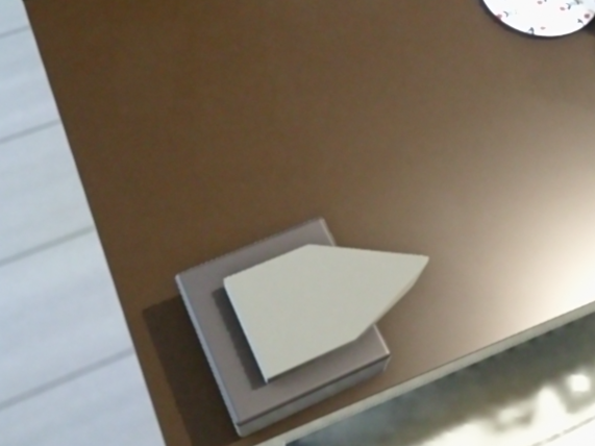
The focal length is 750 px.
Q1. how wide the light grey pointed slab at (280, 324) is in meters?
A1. Roughly 0.064 m.

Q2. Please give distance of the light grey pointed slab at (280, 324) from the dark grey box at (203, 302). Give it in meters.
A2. approx 0.051 m

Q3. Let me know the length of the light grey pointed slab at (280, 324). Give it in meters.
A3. I'd say 0.116 m.

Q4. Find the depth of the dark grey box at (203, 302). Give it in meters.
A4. 0.449 m.

